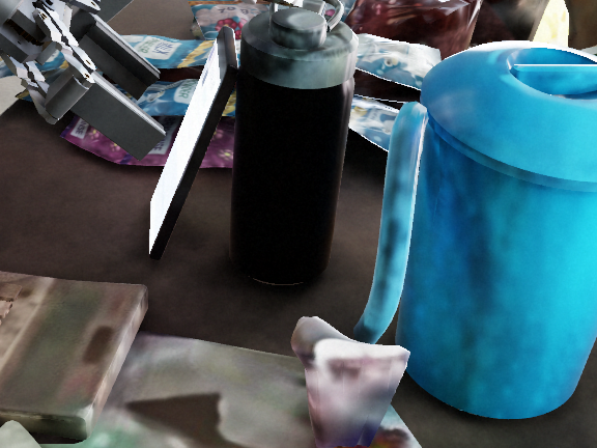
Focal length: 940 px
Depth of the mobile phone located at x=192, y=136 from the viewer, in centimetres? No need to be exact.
approximately 62 centimeters
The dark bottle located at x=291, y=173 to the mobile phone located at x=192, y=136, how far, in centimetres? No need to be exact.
approximately 8 centimeters
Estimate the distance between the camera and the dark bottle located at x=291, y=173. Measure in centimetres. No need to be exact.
approximately 58 centimeters
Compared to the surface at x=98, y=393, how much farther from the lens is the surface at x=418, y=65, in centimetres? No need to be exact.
approximately 27 centimeters
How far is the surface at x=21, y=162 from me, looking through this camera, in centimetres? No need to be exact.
approximately 74 centimeters
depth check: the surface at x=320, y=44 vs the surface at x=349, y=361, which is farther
the surface at x=320, y=44
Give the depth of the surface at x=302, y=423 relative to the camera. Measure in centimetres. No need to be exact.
approximately 54 centimeters
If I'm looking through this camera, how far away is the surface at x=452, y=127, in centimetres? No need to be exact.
approximately 47 centimeters
